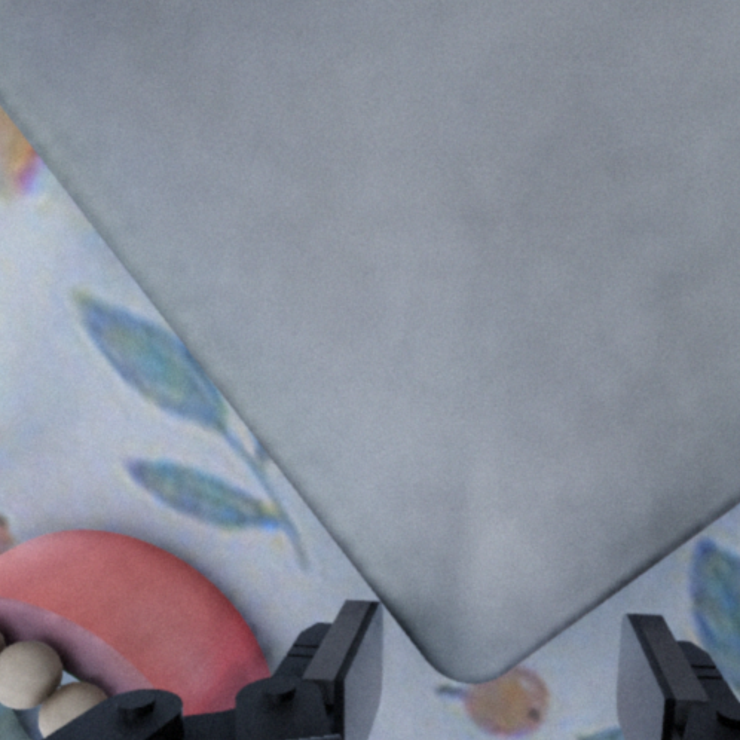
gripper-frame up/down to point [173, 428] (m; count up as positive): 0.04
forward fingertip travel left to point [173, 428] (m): 0.06
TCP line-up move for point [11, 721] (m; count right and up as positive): (-0.15, -0.06)
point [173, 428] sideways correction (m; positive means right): -0.09
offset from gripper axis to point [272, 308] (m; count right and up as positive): (-0.04, 0.07)
